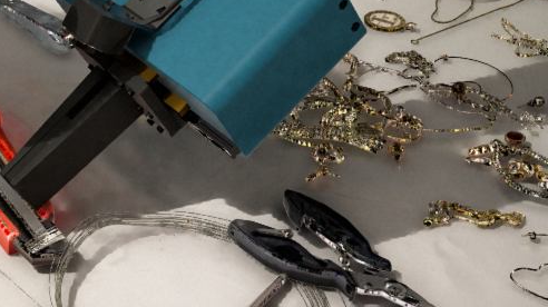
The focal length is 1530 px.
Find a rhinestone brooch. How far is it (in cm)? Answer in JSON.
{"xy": [334, 114], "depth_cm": 83.7}
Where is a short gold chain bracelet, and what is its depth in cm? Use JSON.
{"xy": [491, 215], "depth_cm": 75.8}
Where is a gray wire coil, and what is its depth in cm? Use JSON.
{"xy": [118, 223], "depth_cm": 72.8}
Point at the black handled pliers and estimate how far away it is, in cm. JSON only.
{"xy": [339, 235], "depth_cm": 73.0}
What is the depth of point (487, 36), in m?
0.93
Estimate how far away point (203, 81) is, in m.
0.69
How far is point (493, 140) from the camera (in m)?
0.82
